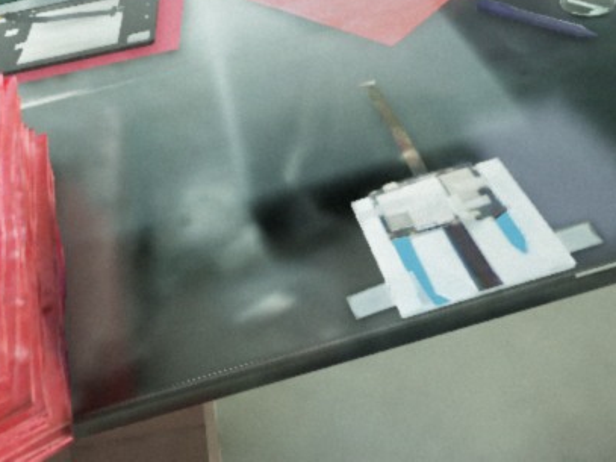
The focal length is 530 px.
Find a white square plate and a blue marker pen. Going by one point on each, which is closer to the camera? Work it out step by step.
White square plate: at (477, 220), depth ≈ 40.9 cm
Blue marker pen: at (528, 18), depth ≈ 56.5 cm
Compare the depths: 40.9 < 56.5
Closer to the camera: white square plate
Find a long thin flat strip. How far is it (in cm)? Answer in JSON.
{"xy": [410, 158], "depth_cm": 46.4}
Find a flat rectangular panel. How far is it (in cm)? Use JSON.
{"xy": [153, 9], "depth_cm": 69.5}
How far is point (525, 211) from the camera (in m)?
0.405
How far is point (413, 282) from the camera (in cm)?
38.1
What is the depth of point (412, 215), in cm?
41.6
